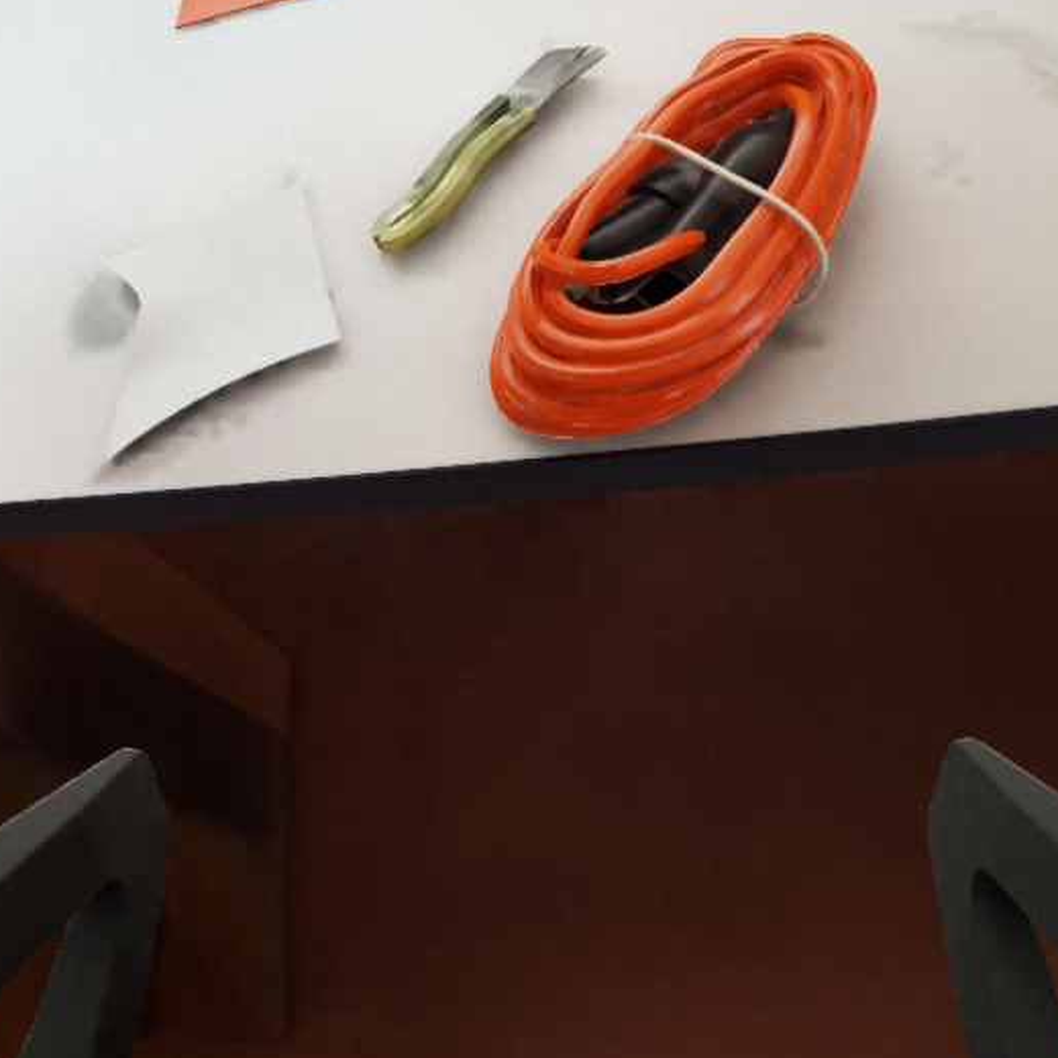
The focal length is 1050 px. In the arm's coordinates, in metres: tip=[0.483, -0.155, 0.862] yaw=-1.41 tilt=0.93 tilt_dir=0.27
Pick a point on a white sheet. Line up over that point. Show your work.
White sheet: pixel (190, 296)
Going straight down, the gripper lands at: (716, 901)
Error right in the picture ≈ -0.146 m
Error up in the picture ≈ 0.173 m
Picture right, in the arm's axes = (cos(yaw), sin(yaw)) = (cos(-1.41), sin(-1.41)) = (0.160, -0.987)
Picture up, in the arm's axes = (-sin(yaw), cos(yaw)) = (0.987, 0.160)
Move = error right * picture right + error up * picture up = -0.146 * (0.160, -0.987) + 0.173 * (0.987, 0.160) = (0.147, 0.172) m
Target = tip + move = (0.483, -0.155) + (0.147, 0.172) = (0.630, 0.017) m
Length of the move = sqrt(0.147^2 + 0.172^2) = 0.226 m
Lined up to begin with (within 0.02 m)? 0.226 >= 0.02, so no
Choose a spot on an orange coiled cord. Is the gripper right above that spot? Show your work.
Orange coiled cord: pixel (626, 369)
Going straight down, the gripper lands at: (716, 901)
Error right in the picture ≈ 0.000 m
Error up in the picture ≈ 0.117 m
Picture right, in the arm's axes = (cos(yaw), sin(yaw)) = (cos(-1.41), sin(-1.41)) = (0.160, -0.987)
Picture up, in the arm's axes = (-sin(yaw), cos(yaw)) = (0.987, 0.160)
Move = error right * picture right + error up * picture up = 0.000 * (0.160, -0.987) + 0.117 * (0.987, 0.160) = (0.115, 0.019) m
Target = tip + move = (0.483, -0.155) + (0.115, 0.019) = (0.598, -0.136) m
Length of the move = sqrt(0.115^2 + 0.019^2) = 0.117 m
Lined up (within 0.02 m)? 0.117 >= 0.02, so no
